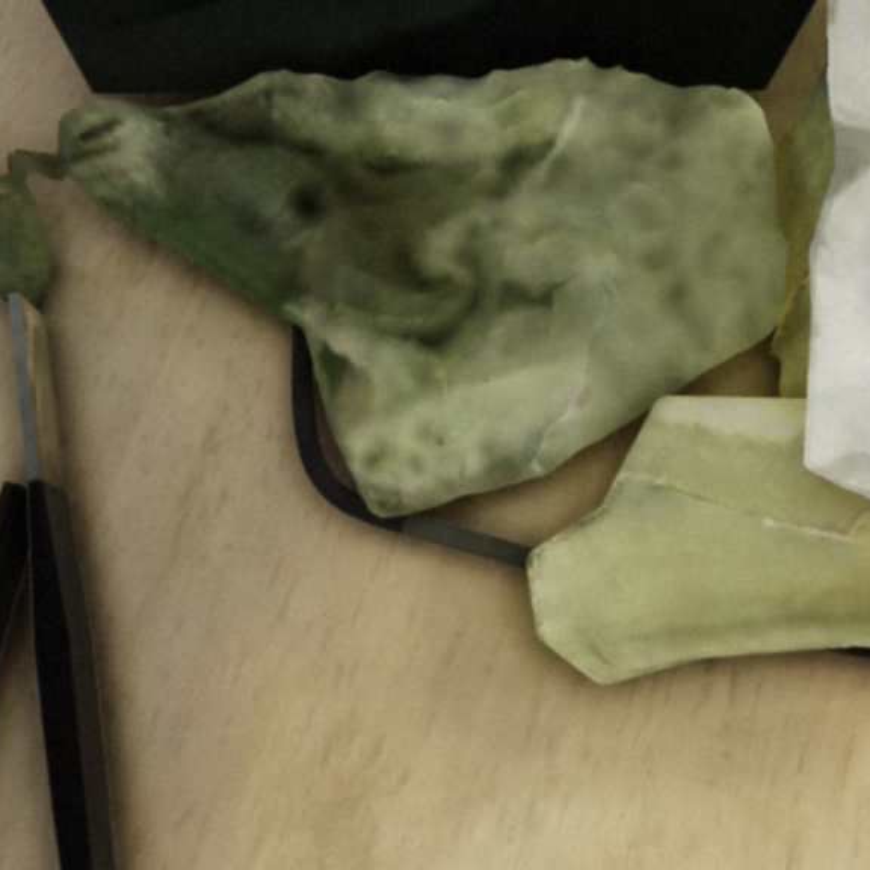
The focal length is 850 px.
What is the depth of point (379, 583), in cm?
23.4
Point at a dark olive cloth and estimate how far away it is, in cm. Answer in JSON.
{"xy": [606, 237], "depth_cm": 21.7}
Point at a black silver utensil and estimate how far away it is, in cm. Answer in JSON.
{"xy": [74, 807], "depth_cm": 19.7}
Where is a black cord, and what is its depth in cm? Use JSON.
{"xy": [302, 397], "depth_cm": 24.4}
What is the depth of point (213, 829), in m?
0.216
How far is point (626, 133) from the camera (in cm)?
23.4
